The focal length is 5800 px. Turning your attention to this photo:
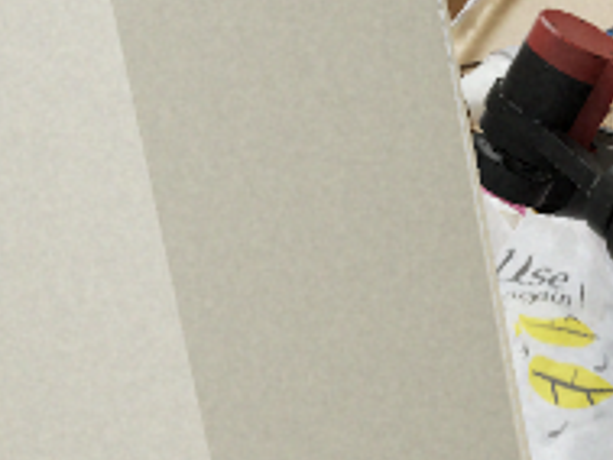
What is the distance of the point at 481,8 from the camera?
3.743 meters

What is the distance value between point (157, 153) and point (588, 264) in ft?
4.423

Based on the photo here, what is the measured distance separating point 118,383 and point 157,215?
88 millimetres

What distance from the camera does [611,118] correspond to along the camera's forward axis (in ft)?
11.801

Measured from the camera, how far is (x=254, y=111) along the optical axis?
1.955m

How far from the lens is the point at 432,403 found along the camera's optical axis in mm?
2068

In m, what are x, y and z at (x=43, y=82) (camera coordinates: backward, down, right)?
(-1.934, -0.049, -0.088)

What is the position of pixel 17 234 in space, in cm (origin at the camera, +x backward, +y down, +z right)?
(-198.9, 0.2, -9.9)

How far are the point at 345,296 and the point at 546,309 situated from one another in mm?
1209

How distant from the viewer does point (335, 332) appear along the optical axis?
6.614 feet

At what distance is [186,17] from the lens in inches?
75.49

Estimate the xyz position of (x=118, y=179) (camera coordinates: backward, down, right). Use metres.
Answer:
(-1.934, -0.017, -0.063)

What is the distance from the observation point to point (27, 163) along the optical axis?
1.964m

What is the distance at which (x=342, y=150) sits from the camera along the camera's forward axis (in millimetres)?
1995

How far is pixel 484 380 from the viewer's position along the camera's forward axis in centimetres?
208.8
